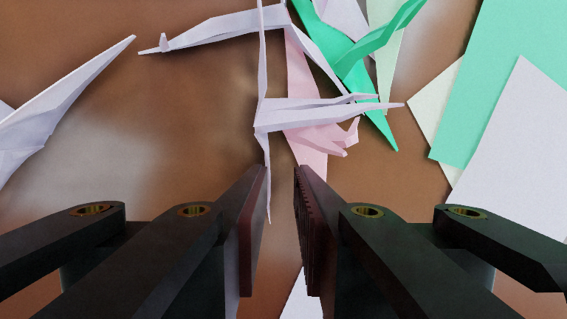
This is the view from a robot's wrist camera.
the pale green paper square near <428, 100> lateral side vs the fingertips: Right
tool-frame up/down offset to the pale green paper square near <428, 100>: Up 1.9 inches
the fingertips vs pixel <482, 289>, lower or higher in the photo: Higher
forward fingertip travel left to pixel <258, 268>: 0.7 inches
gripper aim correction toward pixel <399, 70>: Right 3.0 inches / up 2.7 inches
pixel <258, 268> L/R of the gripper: Left
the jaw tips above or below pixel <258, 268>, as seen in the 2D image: Above
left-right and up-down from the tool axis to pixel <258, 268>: Left 0.6 inches / down 2.3 inches
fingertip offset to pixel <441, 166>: Right 4.6 inches / up 0.1 inches / forward 1.8 inches
